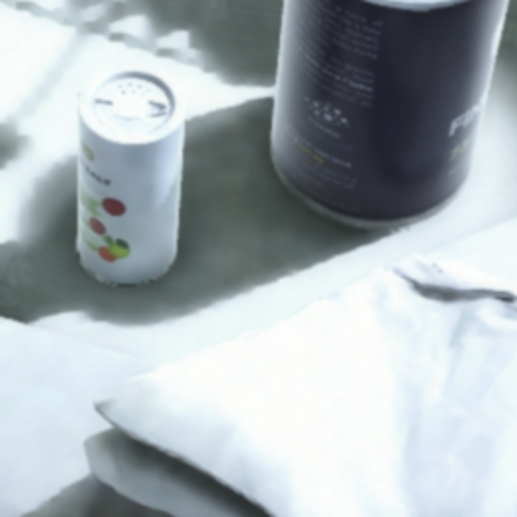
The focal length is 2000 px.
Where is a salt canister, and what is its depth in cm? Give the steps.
Position in the image: (381, 82)
Edges: (284, 11), (495, 58)
Size in the image = √((495 - 284)² + (58 - 11)²) = 216 px
Real size ≈ 8.2 cm
Depth = focal length · real size / size in the image = 2000 · 8.2 / 216 = 75.9 cm
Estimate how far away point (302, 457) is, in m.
0.65
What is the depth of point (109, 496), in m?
0.72
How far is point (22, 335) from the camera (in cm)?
77.1
